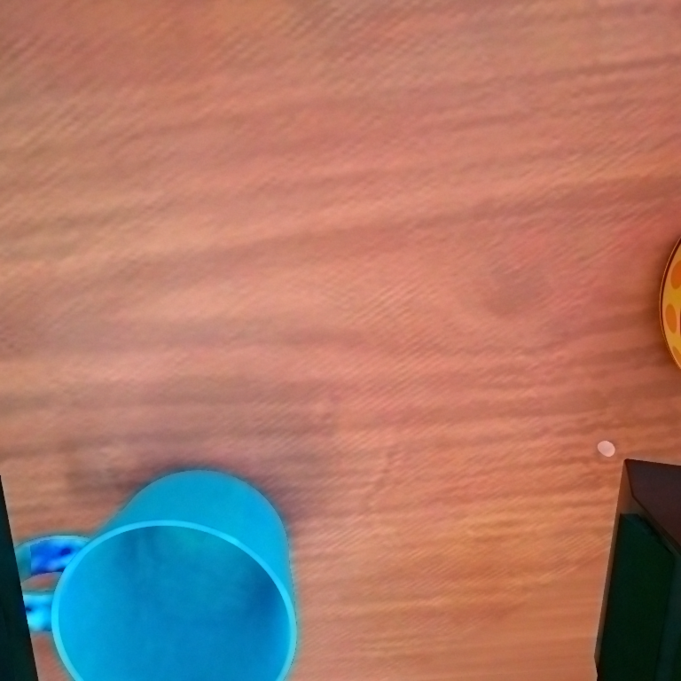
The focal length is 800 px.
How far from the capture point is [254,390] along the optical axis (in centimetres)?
21.0

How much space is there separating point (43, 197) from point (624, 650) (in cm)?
17.3

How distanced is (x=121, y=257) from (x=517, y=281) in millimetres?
99

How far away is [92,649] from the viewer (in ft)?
0.633

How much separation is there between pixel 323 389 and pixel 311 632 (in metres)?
0.074

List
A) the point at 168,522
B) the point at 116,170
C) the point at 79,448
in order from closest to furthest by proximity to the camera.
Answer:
the point at 168,522 < the point at 116,170 < the point at 79,448

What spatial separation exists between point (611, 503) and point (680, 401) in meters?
0.033

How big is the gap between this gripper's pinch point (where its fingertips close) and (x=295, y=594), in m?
0.160

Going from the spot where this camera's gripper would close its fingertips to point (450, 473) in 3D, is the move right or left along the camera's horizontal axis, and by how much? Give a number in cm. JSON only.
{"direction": "right", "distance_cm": 3.2}

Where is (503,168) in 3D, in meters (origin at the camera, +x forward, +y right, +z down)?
(0.192, 0.039, -0.041)

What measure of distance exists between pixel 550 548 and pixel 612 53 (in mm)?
128

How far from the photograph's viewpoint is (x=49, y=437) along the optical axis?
216 mm

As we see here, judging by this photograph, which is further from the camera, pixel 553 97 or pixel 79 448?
pixel 79 448

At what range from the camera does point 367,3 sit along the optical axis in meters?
0.182

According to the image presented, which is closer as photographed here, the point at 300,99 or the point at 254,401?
the point at 300,99

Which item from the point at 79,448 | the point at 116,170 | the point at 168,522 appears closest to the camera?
the point at 168,522

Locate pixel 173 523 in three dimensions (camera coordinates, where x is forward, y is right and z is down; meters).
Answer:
(0.173, -0.036, 0.039)

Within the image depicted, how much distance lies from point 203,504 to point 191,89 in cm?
9.7

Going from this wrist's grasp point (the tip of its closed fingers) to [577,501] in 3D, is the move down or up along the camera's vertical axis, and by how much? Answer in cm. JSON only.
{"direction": "down", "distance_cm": 2.1}

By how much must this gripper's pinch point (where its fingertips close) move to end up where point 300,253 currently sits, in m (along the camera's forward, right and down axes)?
(0.124, -0.008, -0.044)

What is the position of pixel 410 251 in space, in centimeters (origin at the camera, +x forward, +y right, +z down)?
(19.8, 1.7, -2.2)

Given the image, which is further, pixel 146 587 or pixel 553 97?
pixel 146 587

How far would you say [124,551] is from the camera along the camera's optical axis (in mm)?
215

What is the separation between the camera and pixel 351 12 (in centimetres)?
18.3

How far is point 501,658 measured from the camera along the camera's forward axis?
231 millimetres

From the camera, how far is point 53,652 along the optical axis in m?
0.235

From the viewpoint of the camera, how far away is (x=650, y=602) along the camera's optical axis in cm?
6.3
